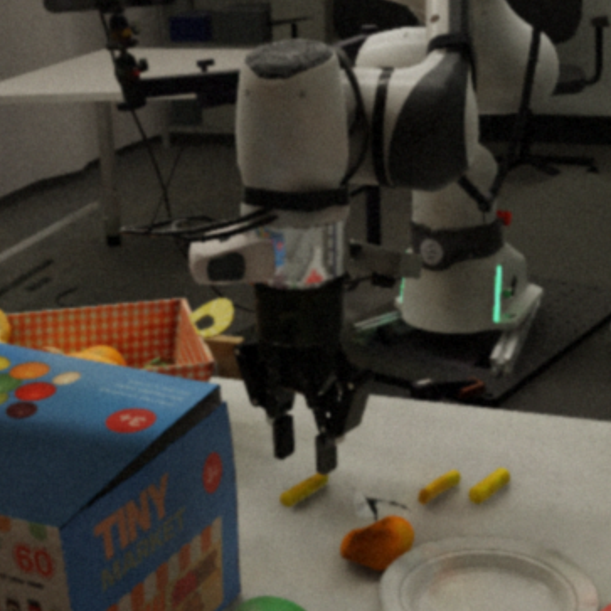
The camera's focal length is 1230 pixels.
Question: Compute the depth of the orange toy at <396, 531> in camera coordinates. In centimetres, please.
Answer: 94.8 centimetres

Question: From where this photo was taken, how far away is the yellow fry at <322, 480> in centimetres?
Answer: 108.3 centimetres

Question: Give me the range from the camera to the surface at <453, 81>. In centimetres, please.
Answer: 99.5 centimetres

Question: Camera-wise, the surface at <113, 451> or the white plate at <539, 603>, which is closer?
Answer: the surface at <113, 451>

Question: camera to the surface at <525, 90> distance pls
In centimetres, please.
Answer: 141.2 centimetres

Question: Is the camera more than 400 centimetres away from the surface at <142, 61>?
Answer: no

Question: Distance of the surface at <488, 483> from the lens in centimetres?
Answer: 105.8 centimetres

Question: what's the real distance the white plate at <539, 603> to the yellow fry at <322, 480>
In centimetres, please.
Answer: 24.7 centimetres

